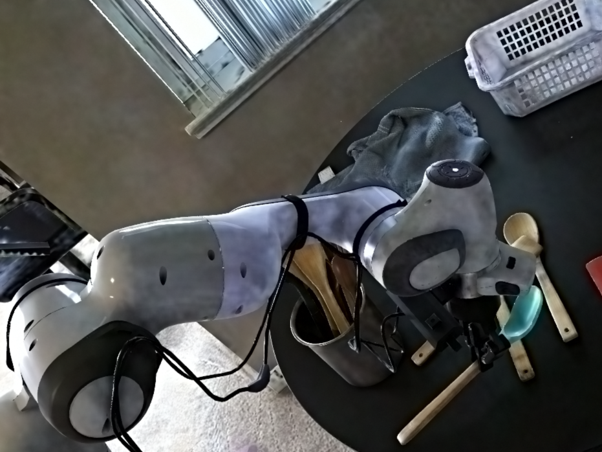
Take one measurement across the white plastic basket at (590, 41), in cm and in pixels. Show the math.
True span ≈ 20.8 cm
Edge pixels: (527, 5), (571, 93)
Span in the image = √((571 - 527)² + (93 - 5)²) = 98 px
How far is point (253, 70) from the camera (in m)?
2.039
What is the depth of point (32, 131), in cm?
186.1
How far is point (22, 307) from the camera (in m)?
0.847
